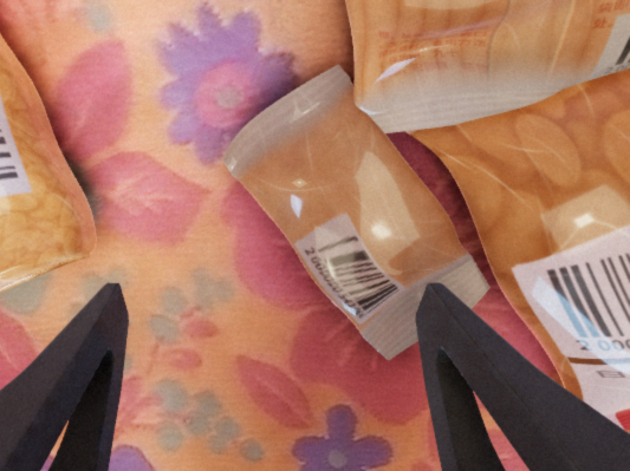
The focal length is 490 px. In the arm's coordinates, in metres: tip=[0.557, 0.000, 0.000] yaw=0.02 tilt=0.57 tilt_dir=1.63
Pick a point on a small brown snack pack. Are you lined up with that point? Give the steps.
Small brown snack pack: at (361, 203)
Going straight down, the gripper lands at: (271, 260)
Error right in the picture ≈ 0.025 m
Error up in the picture ≈ 0.020 m
Picture right, in the arm's axes = (cos(yaw), sin(yaw)) = (cos(0.02), sin(0.02)) = (1.000, 0.020)
Picture up, in the arm's axes = (-sin(yaw), cos(yaw)) = (-0.020, 1.000)
Move = error right * picture right + error up * picture up = 0.025 * (1.000, 0.020) + 0.020 * (-0.020, 1.000) = (0.025, 0.021) m
New position = tip + move = (0.557, 0.000) + (0.025, 0.021) = (0.582, 0.021) m
Length of the move = sqrt(0.025^2 + 0.021^2) = 0.033 m
Lined up (within 0.02 m)? 0.033 >= 0.02, so no
